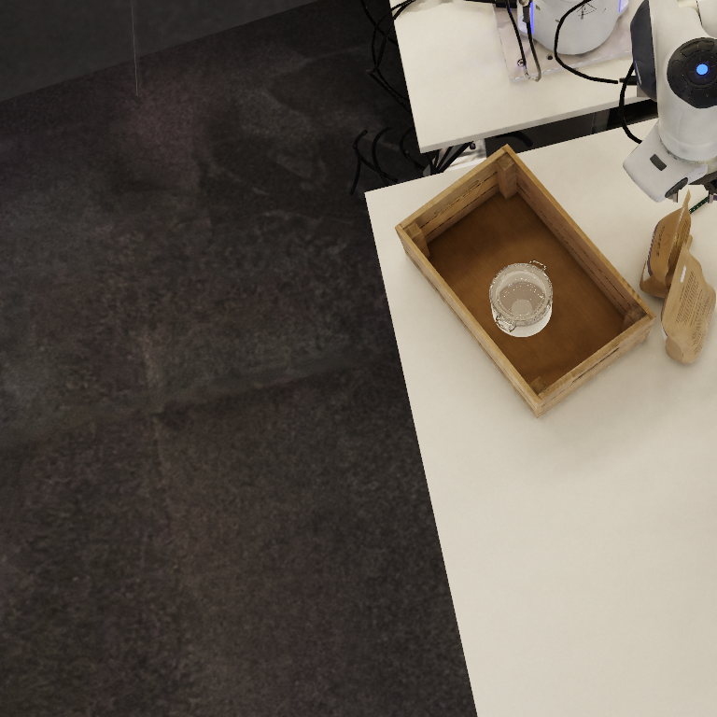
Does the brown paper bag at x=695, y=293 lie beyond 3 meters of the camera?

No

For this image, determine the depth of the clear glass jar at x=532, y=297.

1.61 meters

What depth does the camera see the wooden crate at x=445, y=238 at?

1.77 meters

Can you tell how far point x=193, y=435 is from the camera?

2.54 meters

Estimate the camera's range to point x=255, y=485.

2.49 meters

